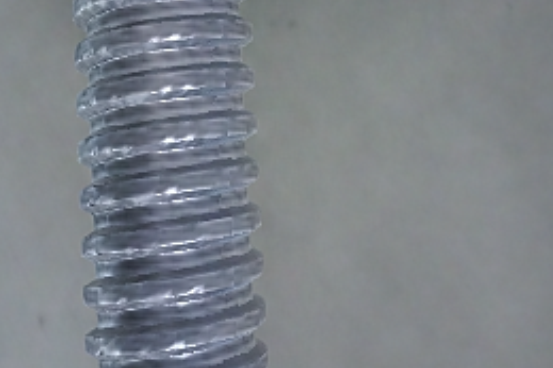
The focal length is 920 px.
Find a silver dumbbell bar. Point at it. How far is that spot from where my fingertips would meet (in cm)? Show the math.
Where the fingertips would meet: pixel (259, 211), depth ≈ 8.1 cm
Silver dumbbell bar: pixel (198, 264), depth ≈ 11.6 cm
Ahead = object depth − fingertip depth = 11.6 − 8.1 = 3.5 cm
Right of the fingertips ≈ -0.9 cm
Down from the fingertips ≈ 1.0 cm
Distance = √(ahead² + right² + down²) = √(3.5² + (-0.9)² + 1.0²) = 3.7 cm
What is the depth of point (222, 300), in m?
0.117
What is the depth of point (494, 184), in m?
0.146
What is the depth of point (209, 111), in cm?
11.8
